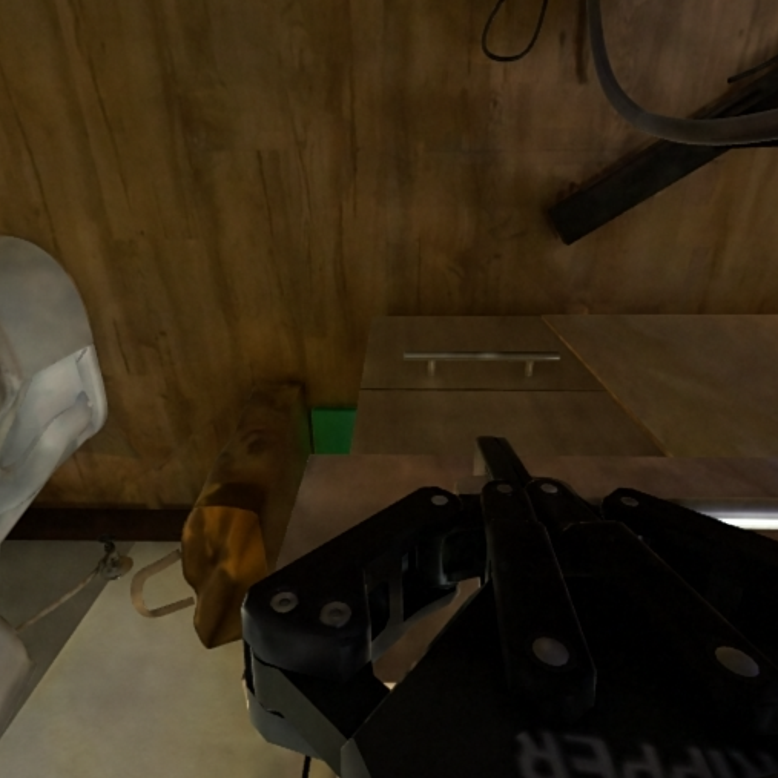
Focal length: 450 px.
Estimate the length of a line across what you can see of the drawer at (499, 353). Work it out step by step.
Real span ≈ 29.8 cm
Opposite edges: (366, 353), (573, 353)
Apparent span = 573 − 366 = 207 px
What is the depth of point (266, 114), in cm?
77.4
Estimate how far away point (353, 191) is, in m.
0.820
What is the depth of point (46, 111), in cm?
78.1
